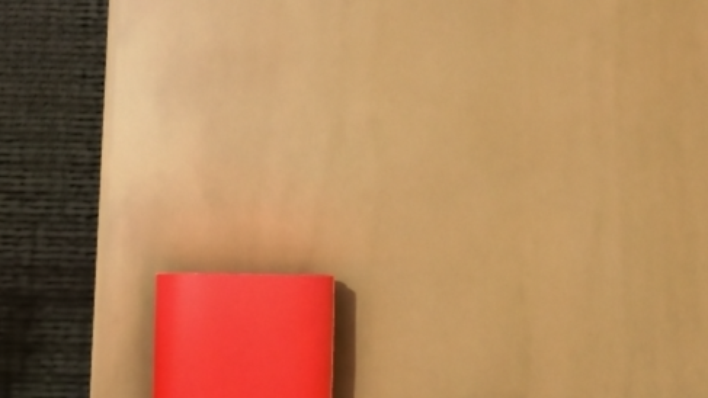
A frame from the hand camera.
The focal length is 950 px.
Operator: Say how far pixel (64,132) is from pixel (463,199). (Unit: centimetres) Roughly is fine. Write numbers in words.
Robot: eighty-four centimetres
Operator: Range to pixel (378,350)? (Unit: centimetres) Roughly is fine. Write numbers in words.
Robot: twenty-four centimetres
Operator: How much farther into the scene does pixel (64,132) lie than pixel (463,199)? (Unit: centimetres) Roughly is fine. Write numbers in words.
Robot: seventy-seven centimetres
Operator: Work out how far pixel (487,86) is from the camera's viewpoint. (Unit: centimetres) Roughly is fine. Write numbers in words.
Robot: twenty-four centimetres
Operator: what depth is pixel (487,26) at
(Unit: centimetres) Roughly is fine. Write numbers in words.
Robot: twenty-five centimetres
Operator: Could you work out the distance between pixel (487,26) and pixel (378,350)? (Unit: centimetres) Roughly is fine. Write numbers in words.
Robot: nine centimetres
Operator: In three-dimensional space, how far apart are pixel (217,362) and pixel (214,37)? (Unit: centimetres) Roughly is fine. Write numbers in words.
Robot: eight centimetres
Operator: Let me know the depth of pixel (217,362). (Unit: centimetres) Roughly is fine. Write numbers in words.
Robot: twenty-two centimetres
